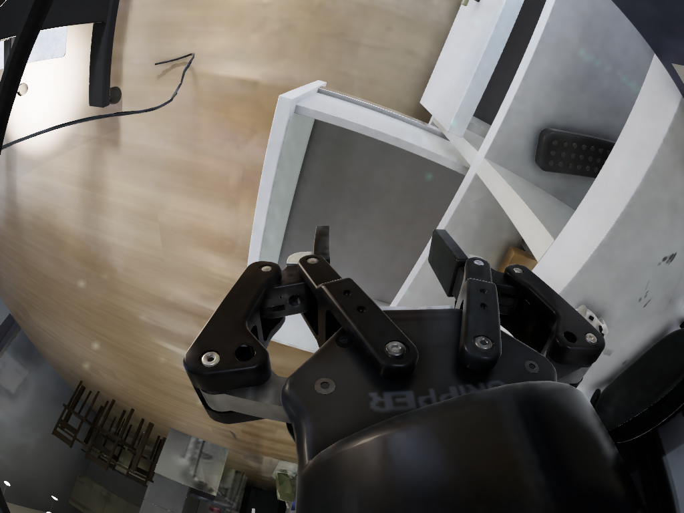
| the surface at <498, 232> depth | 0.34 metres |
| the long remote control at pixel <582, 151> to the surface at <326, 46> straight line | 0.55 metres |
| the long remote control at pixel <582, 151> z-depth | 0.24 metres |
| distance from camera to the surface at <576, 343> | 0.08 metres |
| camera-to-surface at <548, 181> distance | 0.29 metres |
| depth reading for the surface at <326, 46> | 0.54 metres |
